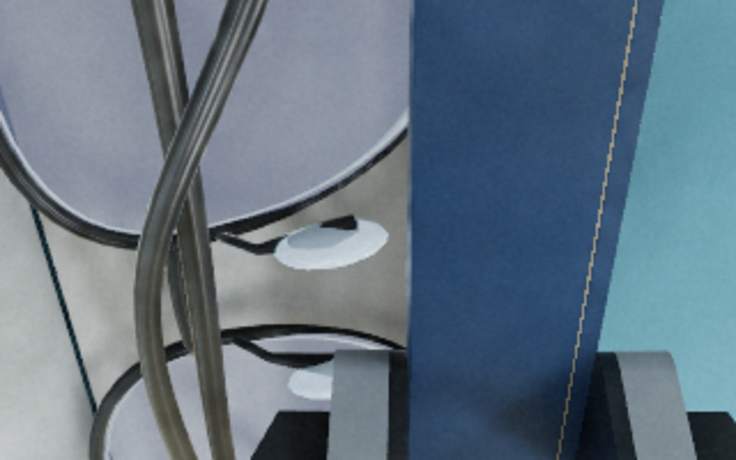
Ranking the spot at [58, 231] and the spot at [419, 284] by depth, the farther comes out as the spot at [58, 231].
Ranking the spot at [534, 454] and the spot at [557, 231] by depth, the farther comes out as the spot at [534, 454].
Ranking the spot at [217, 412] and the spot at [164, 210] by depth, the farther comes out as the spot at [217, 412].
